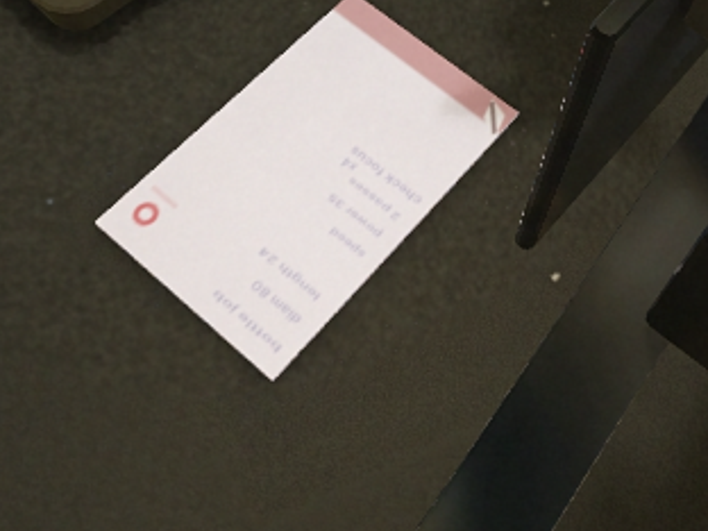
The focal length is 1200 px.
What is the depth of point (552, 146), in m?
0.23
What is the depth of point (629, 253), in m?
0.23
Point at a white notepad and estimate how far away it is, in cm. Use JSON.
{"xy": [255, 175], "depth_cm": 44.1}
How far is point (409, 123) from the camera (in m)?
0.46
